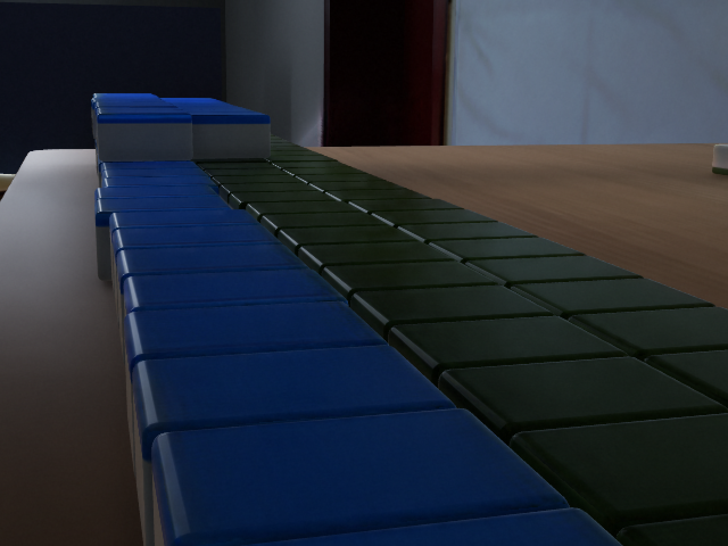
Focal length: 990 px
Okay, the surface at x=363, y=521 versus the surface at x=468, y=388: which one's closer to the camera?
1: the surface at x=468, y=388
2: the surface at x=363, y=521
2
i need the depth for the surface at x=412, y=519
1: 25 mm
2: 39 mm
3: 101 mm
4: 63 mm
3
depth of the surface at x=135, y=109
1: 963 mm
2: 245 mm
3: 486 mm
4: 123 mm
3
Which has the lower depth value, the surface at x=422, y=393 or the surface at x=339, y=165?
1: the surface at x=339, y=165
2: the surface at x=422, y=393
2
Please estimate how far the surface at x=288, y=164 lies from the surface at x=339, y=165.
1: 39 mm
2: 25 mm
2
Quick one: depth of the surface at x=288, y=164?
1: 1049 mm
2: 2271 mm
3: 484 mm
3
